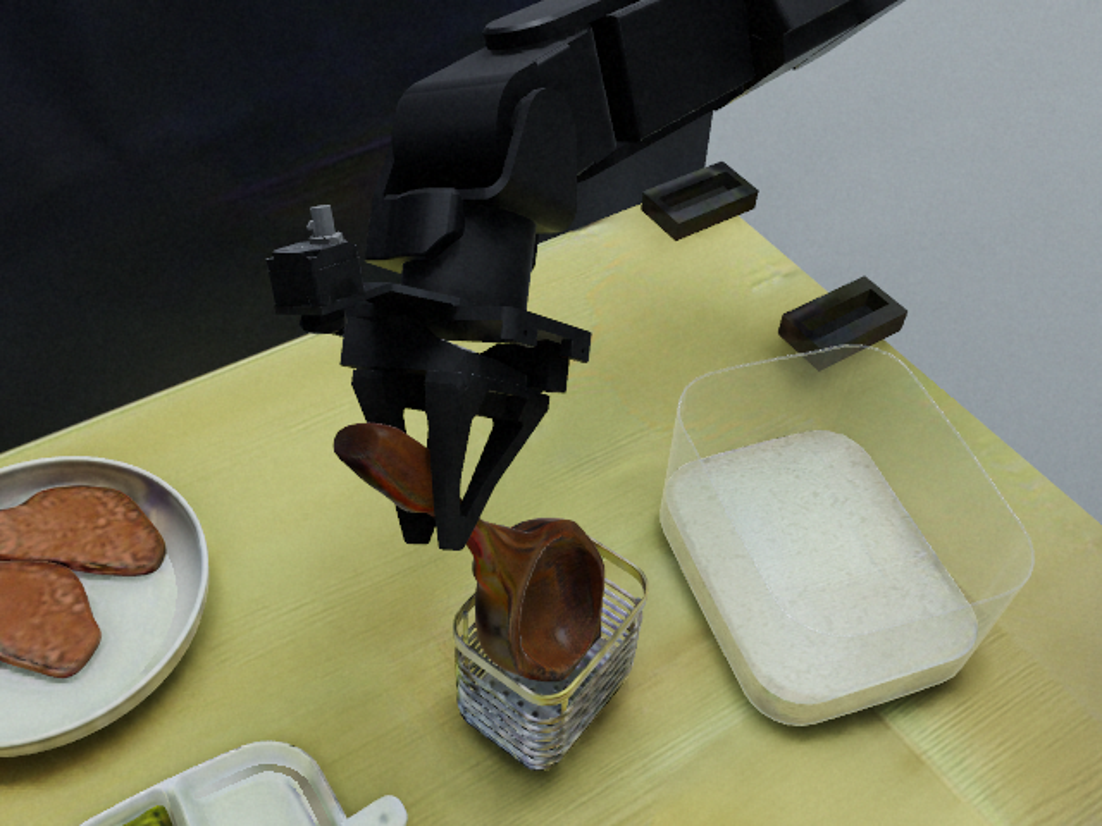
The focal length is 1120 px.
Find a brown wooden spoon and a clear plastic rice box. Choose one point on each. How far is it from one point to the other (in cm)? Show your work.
Brown wooden spoon: at (532, 616), depth ~ 59.4 cm
Clear plastic rice box: at (806, 689), depth ~ 62.4 cm
Offset in the image plane ~ 15.8 cm
Depth offset = 62.4 - 59.4 = 3.0 cm
Distance = sqrt(offset in the image plane**2 + depth offset**2) = sqrt(15.8**2 + 3.0**2) = 16.1 cm
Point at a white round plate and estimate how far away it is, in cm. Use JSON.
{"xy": [150, 615], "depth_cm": 69.0}
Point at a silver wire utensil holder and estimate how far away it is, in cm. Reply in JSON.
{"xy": [527, 706], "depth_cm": 65.8}
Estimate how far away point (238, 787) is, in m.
0.624
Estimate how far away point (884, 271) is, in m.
2.093
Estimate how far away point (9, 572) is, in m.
0.693
